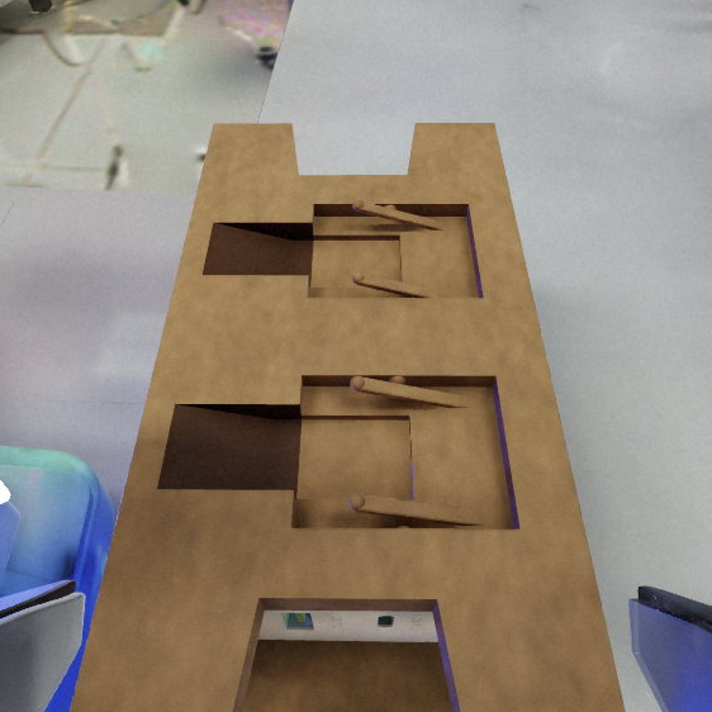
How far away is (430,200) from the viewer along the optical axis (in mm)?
131

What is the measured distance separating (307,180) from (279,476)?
0.07m

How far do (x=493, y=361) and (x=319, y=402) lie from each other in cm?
3.1

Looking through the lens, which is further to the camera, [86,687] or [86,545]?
[86,545]

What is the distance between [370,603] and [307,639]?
0.04m

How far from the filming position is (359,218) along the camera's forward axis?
0.435ft

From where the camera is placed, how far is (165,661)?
7.9 centimetres

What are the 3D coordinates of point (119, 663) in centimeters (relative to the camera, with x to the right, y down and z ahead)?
(-3.0, 3.9, 7.8)

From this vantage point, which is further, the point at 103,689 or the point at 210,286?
the point at 210,286

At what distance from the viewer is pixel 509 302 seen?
0.11 metres

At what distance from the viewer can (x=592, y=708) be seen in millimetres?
75

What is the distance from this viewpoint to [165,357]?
0.11m

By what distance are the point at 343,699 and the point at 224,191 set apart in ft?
0.34

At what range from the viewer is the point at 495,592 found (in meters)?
0.08

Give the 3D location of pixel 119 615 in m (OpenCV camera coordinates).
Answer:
(-0.031, 0.034, 0.082)

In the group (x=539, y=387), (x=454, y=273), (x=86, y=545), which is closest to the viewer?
(x=539, y=387)

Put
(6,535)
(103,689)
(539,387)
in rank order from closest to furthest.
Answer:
1. (103,689)
2. (539,387)
3. (6,535)

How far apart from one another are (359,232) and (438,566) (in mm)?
72

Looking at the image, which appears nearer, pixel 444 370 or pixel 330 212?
pixel 444 370

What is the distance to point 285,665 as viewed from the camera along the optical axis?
0.12 metres

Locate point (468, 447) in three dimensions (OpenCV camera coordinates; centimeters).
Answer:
(1.8, 1.5, 10.0)

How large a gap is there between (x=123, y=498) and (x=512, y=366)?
66 mm

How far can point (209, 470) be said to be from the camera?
3.80 inches
